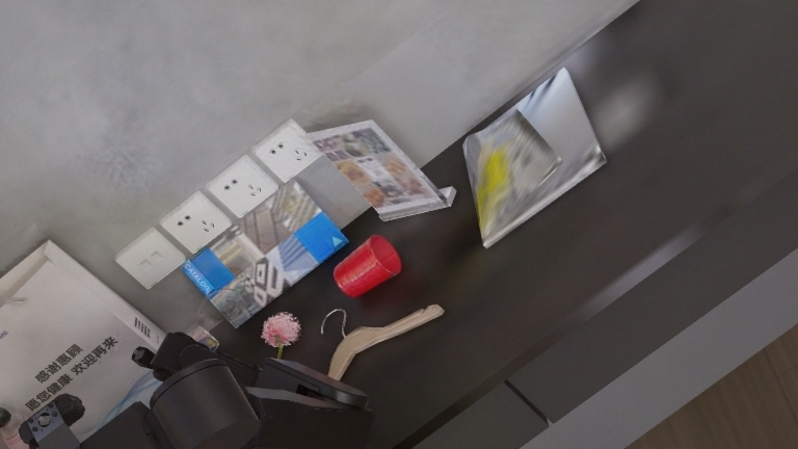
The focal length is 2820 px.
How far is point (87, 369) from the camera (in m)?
4.714
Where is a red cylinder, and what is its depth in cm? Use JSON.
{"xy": [380, 266], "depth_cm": 453.6}
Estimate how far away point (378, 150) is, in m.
4.550
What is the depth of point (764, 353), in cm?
507.0
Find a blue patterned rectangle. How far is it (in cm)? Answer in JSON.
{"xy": [244, 254], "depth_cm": 474.2}
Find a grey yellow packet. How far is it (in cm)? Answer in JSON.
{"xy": [553, 114], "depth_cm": 455.8}
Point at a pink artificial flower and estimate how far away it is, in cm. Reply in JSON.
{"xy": [284, 322], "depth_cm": 463.2}
